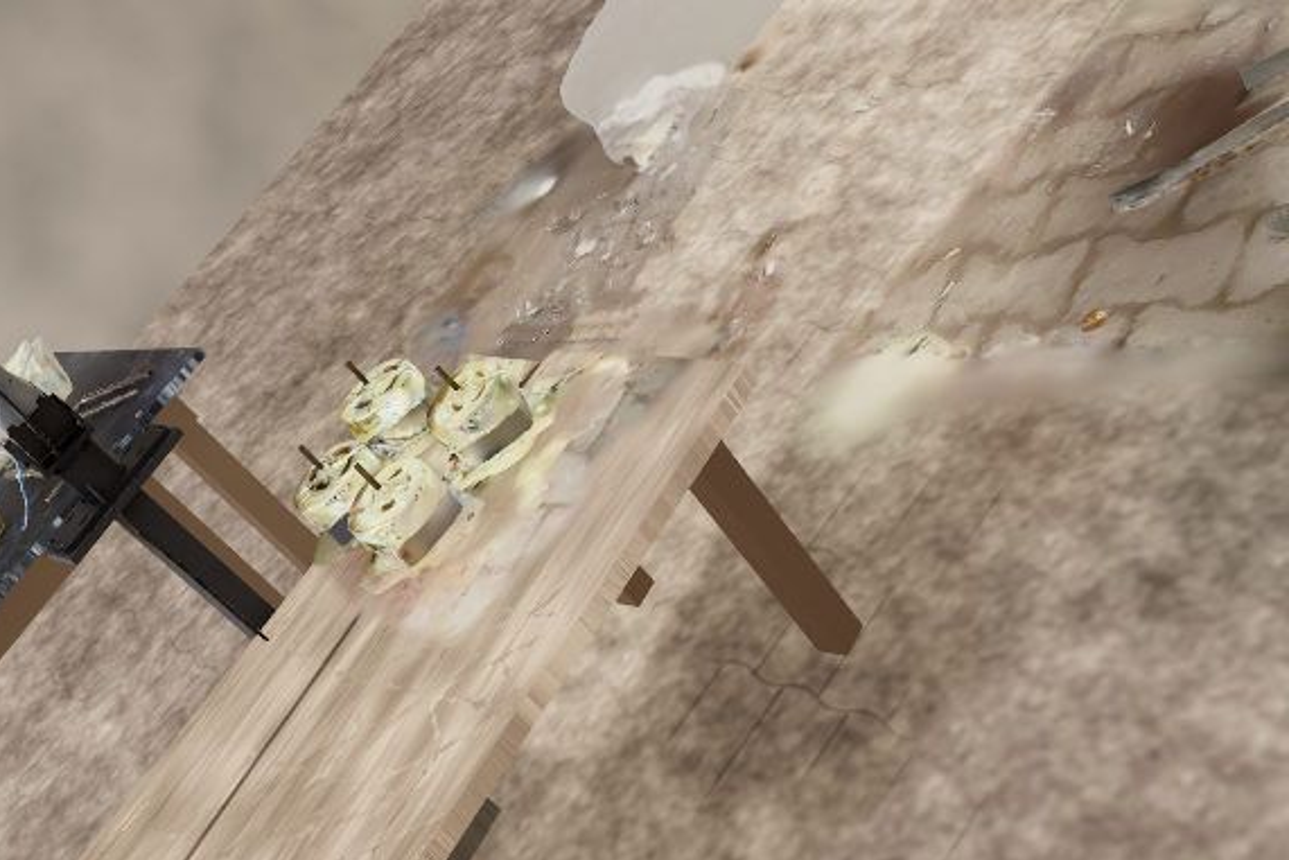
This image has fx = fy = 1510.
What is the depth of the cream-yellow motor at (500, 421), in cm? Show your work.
Real span ≈ 15.2 cm
Endpoints: (431, 430), (555, 415)
Span in the image = √((555 − 431)² + (430 − 415)²) = 125 px
Depth = focal length × real span / span in the image = 1510 × 15.2 / 125 = 183.6 cm
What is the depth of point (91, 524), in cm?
182.1
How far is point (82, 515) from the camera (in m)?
1.843
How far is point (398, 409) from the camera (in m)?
1.965
